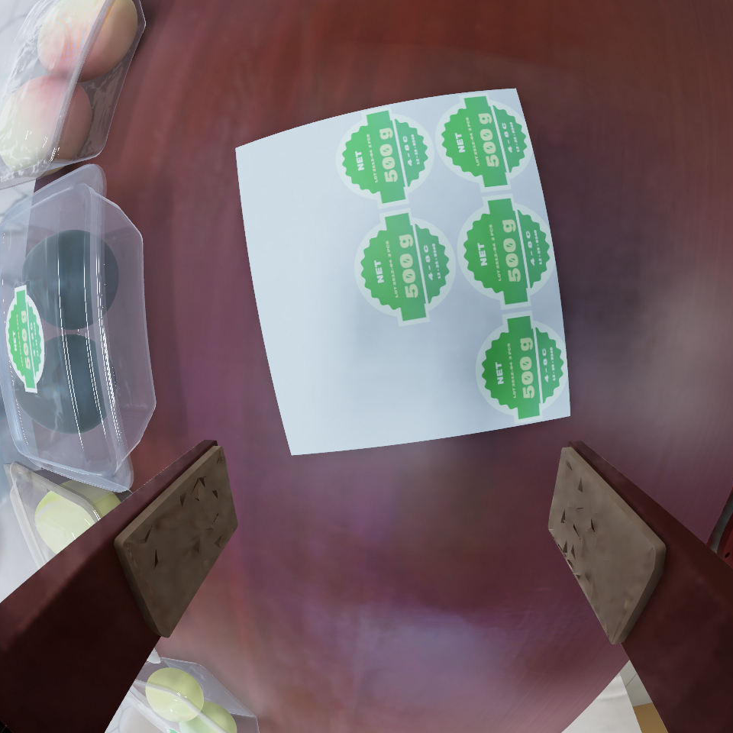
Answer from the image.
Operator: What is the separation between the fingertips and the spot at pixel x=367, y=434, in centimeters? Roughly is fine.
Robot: 12 cm.
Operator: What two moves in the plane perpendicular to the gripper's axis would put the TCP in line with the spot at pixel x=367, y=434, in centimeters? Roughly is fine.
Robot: 2 cm to the left, 3 cm down.
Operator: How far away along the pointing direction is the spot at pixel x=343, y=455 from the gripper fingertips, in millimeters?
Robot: 121 mm.
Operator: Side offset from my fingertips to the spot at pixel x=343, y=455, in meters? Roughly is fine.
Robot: 0.03 m to the left.
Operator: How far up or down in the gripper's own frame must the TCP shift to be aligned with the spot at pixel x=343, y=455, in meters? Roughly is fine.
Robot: 0.05 m down.
